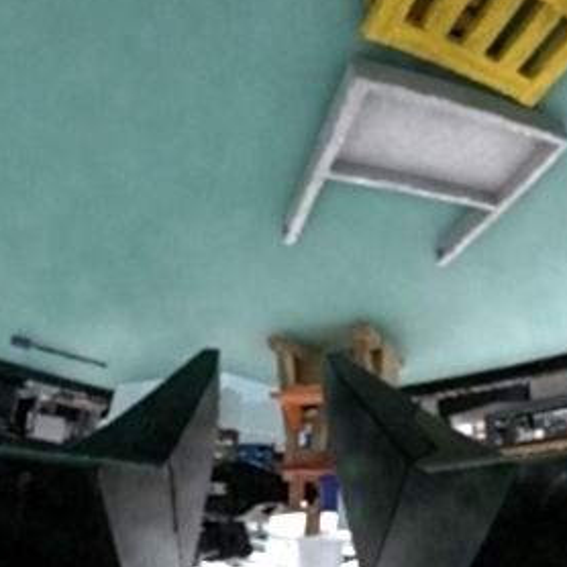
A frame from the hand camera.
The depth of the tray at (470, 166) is 0.185 metres.
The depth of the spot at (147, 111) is 0.165 metres.
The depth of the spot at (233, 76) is 0.151 metres.
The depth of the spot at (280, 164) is 0.196 metres.
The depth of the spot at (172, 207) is 0.227 metres.
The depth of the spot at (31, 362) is 0.572 metres.
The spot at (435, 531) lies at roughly 0.052 metres from the camera.
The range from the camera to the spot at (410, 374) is 0.534 metres.
